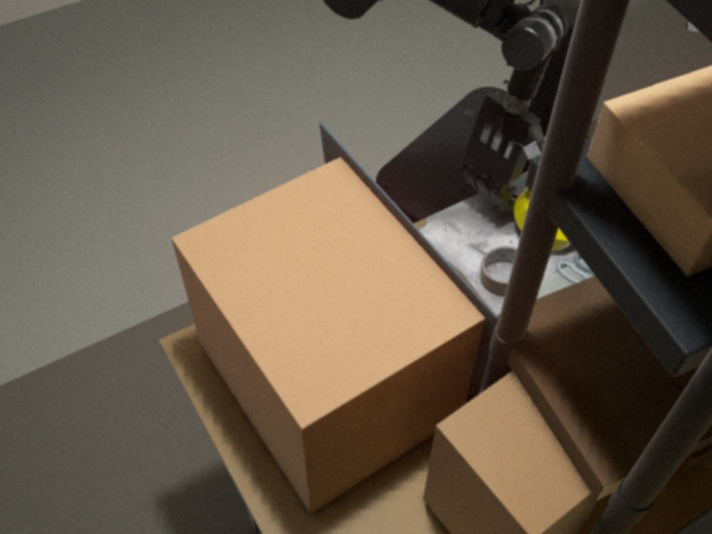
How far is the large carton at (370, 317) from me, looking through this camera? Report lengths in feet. 4 feet
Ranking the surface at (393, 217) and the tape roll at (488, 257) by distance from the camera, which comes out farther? The tape roll at (488, 257)
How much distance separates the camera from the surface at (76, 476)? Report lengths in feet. 7 feet
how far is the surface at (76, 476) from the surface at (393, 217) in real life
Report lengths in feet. 4 feet
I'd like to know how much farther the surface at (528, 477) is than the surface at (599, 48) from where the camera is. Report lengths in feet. 1 foot
